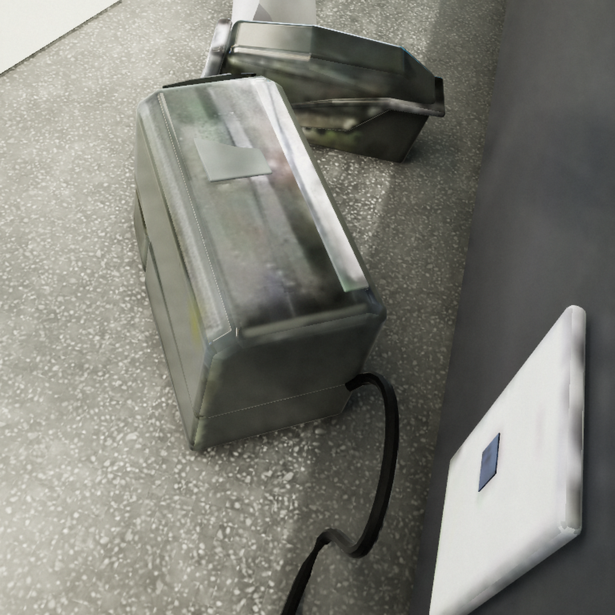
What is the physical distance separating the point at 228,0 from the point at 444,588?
48.1cm

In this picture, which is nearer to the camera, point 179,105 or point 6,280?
point 179,105

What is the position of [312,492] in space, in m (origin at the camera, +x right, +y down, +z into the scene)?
(0.002, 0.089, 0.345)

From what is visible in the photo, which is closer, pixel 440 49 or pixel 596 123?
pixel 596 123

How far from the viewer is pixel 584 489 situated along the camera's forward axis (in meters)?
0.179

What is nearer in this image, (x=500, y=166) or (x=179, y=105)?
(x=179, y=105)

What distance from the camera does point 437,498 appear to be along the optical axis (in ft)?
1.087

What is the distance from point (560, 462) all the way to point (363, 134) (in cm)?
33.0

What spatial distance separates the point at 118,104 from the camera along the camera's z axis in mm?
481

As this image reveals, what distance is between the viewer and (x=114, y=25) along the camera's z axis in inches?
20.85

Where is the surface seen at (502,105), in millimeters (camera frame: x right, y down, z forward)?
(133, -138, 489)

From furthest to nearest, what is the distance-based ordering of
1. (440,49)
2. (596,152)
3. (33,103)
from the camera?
(440,49) → (33,103) → (596,152)

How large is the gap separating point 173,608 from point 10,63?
37.1cm

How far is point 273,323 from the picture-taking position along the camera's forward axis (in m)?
0.278

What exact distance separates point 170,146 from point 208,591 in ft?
0.650

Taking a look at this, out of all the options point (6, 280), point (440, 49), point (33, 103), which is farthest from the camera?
point (440, 49)

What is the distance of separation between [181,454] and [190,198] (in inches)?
4.85

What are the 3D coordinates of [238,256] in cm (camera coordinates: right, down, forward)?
(-2.8, -2.1, 29.4)

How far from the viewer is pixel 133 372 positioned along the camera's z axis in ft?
1.204

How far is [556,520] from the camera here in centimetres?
17.4

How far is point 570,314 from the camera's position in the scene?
209 mm

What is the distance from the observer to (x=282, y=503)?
0.340 m

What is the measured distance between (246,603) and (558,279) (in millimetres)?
189
